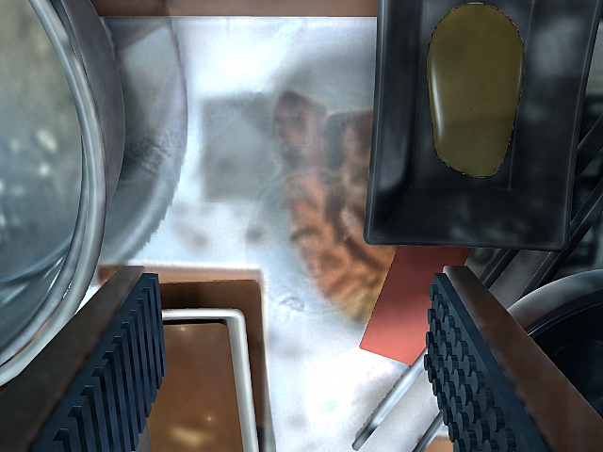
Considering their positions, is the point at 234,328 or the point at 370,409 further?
the point at 370,409

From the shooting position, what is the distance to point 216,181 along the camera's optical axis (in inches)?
8.46

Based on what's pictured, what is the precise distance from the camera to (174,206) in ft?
0.718

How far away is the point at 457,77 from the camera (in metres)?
0.187

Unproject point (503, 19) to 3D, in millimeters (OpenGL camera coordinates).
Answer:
(64, 66, -182)

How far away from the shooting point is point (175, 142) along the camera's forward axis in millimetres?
212

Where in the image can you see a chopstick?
(406, 383)

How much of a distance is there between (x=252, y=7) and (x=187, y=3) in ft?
0.075

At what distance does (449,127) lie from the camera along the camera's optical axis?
0.629 feet

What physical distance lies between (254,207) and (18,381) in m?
0.146

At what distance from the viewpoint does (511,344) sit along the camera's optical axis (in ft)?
0.275

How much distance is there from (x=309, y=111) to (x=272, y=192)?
0.033 m

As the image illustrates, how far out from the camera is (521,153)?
7.62 inches

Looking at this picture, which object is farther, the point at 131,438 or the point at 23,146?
the point at 23,146

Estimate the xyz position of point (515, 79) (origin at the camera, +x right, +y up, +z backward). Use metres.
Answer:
(0.070, 0.048, -0.186)

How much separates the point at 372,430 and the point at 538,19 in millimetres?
168

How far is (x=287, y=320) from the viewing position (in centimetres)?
23.1

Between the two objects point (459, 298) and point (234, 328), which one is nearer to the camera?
point (459, 298)
